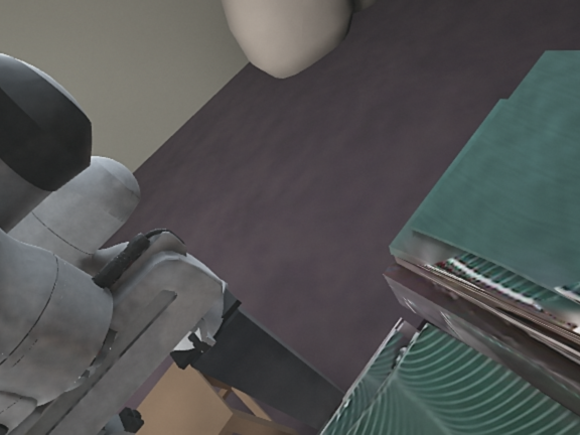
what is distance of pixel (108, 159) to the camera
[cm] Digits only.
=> 52.7
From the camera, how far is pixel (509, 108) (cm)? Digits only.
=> 53.4
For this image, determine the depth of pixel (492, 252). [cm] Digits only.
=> 41.8
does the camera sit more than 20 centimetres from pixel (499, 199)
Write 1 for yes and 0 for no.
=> 1
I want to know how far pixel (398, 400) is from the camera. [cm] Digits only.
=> 43.7
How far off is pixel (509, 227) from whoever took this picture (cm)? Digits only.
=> 42.5
